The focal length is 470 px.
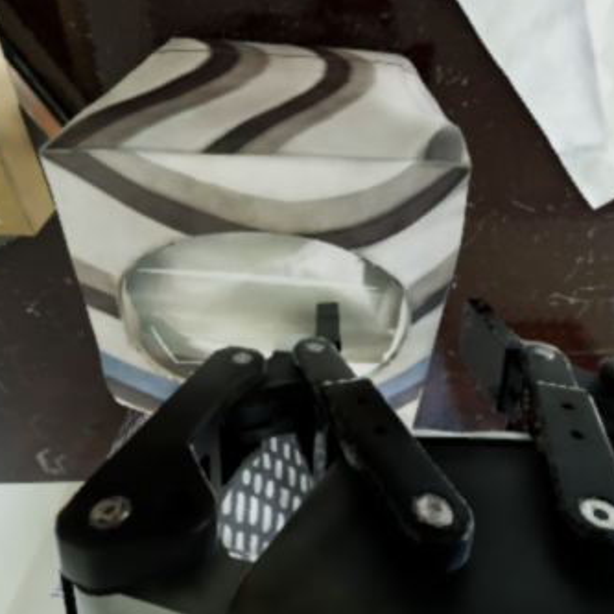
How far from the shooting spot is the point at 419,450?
0.084m

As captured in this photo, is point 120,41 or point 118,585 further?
point 120,41

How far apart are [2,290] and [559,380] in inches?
13.08

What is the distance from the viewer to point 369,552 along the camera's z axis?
0.074 m

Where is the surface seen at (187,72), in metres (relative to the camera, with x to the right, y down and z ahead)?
(-0.041, -0.083, 0.157)

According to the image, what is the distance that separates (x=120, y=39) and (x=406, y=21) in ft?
0.448

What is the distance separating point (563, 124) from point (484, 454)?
20.5cm

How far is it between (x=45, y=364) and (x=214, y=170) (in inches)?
12.12

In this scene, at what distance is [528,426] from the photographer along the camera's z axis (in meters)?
0.104

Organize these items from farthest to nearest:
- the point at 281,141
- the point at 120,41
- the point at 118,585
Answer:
the point at 120,41, the point at 281,141, the point at 118,585

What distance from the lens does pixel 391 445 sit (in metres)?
0.085

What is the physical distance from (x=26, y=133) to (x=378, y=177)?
7.29 inches

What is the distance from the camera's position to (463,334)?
0.166 meters

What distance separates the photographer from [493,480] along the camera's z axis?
8.7 centimetres

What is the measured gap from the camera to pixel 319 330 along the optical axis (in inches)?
5.47

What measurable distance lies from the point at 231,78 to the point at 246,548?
8.72 inches

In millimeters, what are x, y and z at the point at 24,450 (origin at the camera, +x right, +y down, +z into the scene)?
(-240, 118, 436)

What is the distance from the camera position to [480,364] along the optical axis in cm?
15.1

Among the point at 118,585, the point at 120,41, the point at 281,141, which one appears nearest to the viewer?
the point at 118,585

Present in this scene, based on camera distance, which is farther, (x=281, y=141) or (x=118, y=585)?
(x=281, y=141)

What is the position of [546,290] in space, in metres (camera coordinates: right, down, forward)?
(0.160, -0.013, 0.302)

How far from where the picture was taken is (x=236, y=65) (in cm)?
16.9
